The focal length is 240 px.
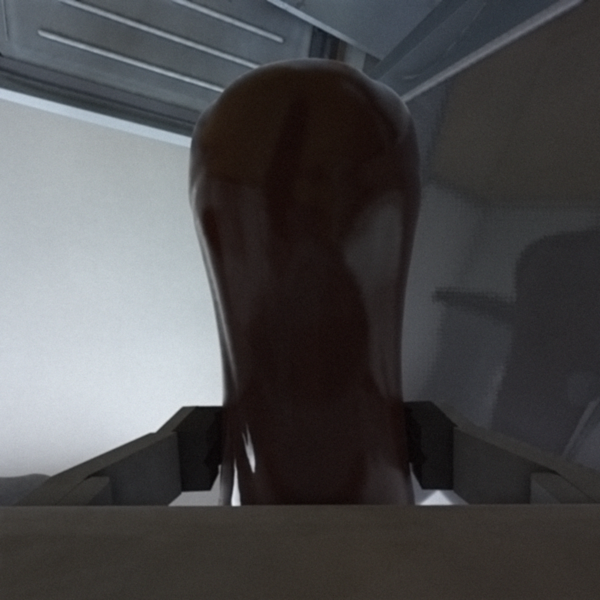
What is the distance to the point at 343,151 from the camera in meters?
0.043

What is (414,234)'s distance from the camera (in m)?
0.060

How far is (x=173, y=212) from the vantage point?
1548mm

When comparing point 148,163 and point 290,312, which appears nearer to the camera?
point 290,312

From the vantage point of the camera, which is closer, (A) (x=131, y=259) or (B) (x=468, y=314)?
(B) (x=468, y=314)

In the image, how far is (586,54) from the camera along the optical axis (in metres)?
0.093

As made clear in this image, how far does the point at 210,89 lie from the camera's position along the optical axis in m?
0.417

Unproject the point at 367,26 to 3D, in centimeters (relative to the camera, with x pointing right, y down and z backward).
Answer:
(11.5, -46.8, -41.1)

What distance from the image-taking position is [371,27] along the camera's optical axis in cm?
41.3

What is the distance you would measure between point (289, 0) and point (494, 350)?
56.2 cm

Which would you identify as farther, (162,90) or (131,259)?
(131,259)

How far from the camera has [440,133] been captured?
5.81 inches

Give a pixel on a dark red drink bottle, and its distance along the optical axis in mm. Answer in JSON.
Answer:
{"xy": [312, 293], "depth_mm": 48}

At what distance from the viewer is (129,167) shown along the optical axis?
1416mm

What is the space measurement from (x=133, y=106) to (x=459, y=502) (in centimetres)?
62.5

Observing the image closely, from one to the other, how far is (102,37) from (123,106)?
0.086m

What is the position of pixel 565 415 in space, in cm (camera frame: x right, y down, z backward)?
(10.2, 4.4, -9.3)

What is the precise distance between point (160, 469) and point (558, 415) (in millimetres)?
141
